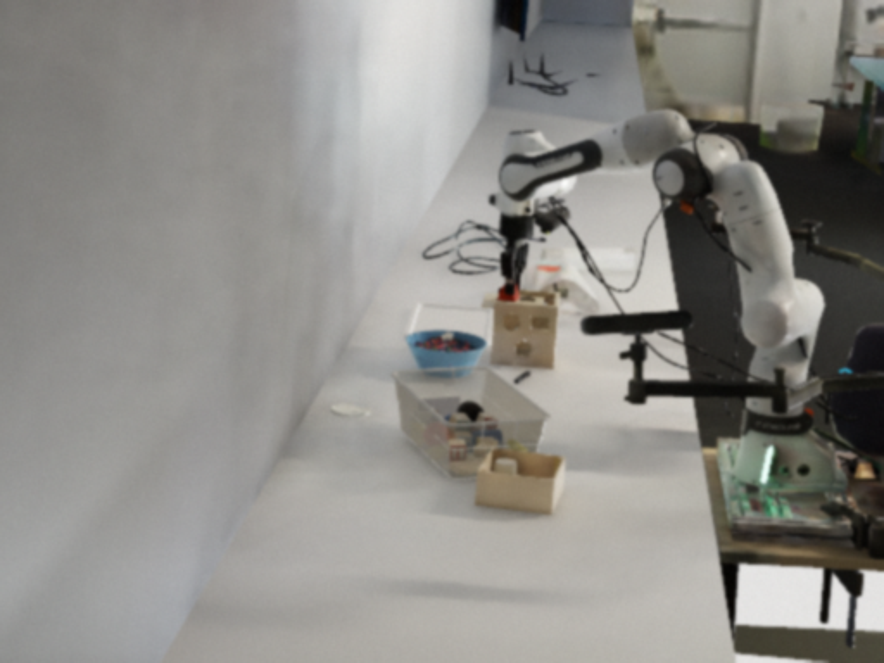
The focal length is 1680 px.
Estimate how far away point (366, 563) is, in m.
2.573
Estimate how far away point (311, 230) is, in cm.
316.8
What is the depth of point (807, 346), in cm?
324.1
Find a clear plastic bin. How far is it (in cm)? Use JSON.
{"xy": [432, 385], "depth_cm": 321.9}
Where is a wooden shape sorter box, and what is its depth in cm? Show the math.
Position in the image: (537, 330)
Endpoints: (492, 326), (557, 331)
Apparent size = sqrt((557 - 492)^2 + (331 - 326)^2) = 65 px
Actual size: about 14.2 cm
Distance from the camera = focal length * actual size / apparent size = 1680 * 14.2 / 65 = 367.0 cm
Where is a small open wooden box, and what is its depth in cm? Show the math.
Position in the image: (532, 473)
Endpoints: (476, 475), (562, 486)
Apparent size = sqrt((562 - 476)^2 + (486 - 475)^2) = 87 px
Actual size: about 15.5 cm
Distance from the camera = focal length * actual size / apparent size = 1680 * 15.5 / 87 = 299.3 cm
